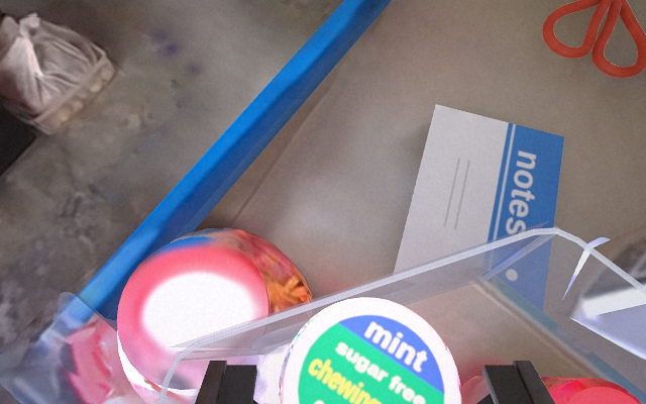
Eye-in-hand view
> If you measured from the camera, would the orange scissors at (547, 26) or the point at (371, 357) be closer? Format: JSON
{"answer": "point at (371, 357)"}
> Depth of the point at (130, 327) from the viewer, in millimeters? Format: JSON
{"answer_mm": 264}
> What is the distance between the orange scissors at (547, 26) and the point at (454, 114), measured point to point, in millimeters? Format: JSON
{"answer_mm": 159}
> So how far away from us is the point at (445, 187) in this picture, in millimeters? Format: JSON
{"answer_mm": 430}
> Give me the depth of the point at (188, 338). Answer in millimeters. Format: JSON
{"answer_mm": 262}
> Of the point at (457, 136) and the point at (127, 286), is the latter farther from the camera? Format: JSON
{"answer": false}
> Camera distance of the point at (454, 114), in millimeters? Format: JSON
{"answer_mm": 460}
